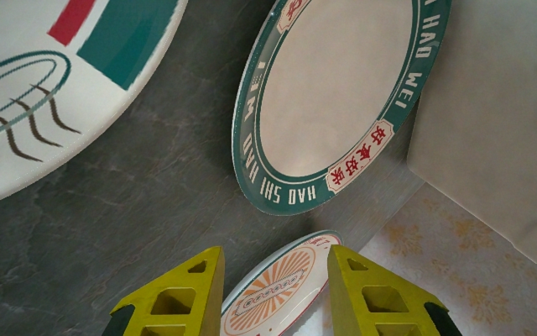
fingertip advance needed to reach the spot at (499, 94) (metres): 0.146
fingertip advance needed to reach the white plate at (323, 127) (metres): 0.108
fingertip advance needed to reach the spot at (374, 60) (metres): 0.136
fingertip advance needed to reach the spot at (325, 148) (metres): 0.111
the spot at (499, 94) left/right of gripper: right
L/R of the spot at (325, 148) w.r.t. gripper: right
